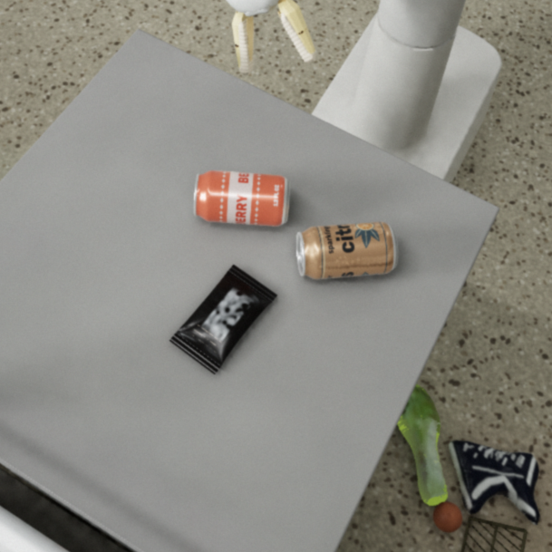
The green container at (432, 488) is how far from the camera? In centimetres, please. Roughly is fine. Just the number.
167
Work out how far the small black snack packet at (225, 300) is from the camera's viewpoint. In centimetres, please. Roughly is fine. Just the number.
91
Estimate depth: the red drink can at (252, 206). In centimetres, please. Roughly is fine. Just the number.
92
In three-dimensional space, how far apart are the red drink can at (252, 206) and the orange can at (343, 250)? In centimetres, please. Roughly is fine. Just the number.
12
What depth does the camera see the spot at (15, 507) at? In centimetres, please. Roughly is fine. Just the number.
122
